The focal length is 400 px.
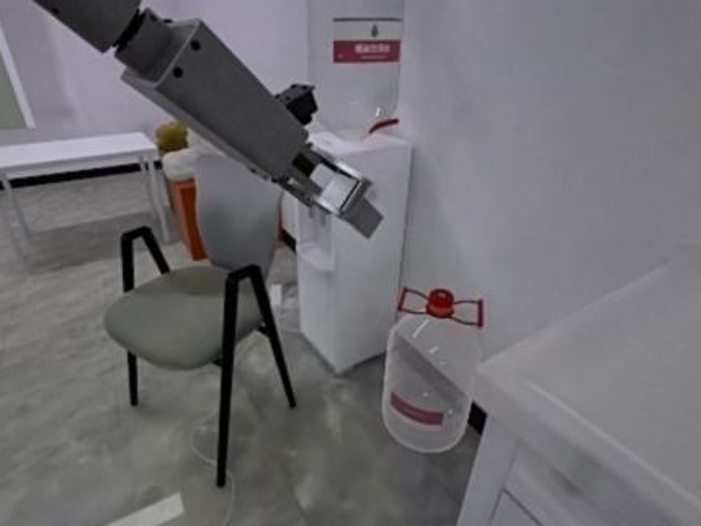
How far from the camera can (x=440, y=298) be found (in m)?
1.098

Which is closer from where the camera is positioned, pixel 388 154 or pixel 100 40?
pixel 100 40

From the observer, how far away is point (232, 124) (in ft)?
0.751

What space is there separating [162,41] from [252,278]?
795 millimetres

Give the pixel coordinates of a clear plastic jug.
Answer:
(422, 407)

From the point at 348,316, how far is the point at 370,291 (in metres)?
0.117

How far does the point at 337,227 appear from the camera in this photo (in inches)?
48.52

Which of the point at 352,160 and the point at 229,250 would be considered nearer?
the point at 352,160

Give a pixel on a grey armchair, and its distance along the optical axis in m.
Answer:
[245,214], 1.248 m

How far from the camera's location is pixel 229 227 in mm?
1287

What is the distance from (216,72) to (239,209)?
1.088m

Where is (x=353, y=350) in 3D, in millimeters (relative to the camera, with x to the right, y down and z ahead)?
(8, 336, 1532)

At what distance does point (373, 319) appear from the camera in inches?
59.74

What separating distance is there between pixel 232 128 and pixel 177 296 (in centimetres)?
102.6

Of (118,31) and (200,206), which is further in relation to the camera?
(200,206)

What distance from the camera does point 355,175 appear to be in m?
0.277

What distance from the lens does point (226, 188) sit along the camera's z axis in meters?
1.259

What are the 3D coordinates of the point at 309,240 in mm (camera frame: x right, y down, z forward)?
(-162, -86, 1522)

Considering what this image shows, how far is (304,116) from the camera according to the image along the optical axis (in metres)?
0.297
